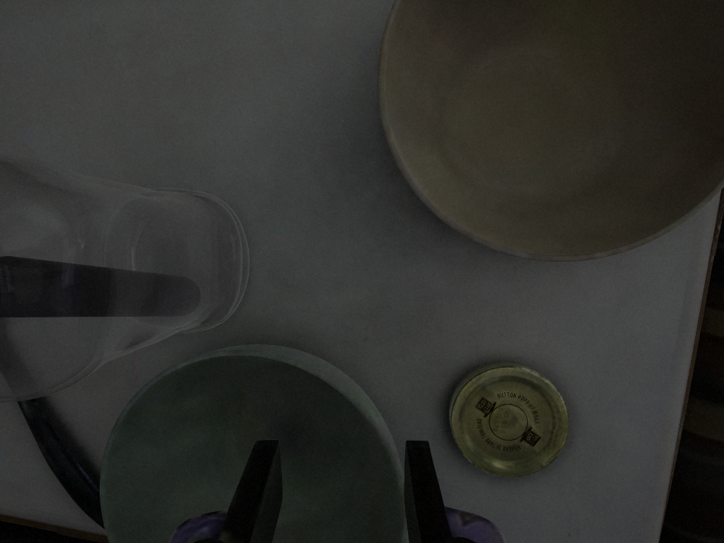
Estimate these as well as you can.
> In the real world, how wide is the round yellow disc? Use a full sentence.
Measured across, the round yellow disc comes to 0.067 m.
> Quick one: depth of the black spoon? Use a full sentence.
The depth of the black spoon is 0.277 m.
